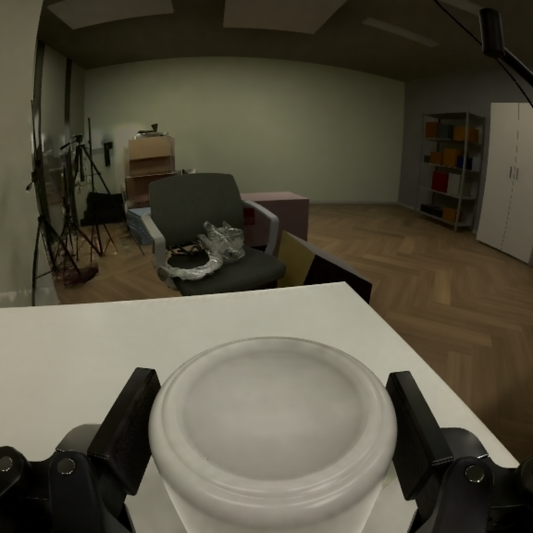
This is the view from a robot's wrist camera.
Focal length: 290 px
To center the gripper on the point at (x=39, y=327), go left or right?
left
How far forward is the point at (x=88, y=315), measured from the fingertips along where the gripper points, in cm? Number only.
21.5
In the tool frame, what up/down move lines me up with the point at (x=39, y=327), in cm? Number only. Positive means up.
-10.9
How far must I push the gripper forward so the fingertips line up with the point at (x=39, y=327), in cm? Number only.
17.2
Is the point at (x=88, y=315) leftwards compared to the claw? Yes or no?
Yes
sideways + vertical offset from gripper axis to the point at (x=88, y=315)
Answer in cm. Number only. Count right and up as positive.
[-25.8, -10.8]
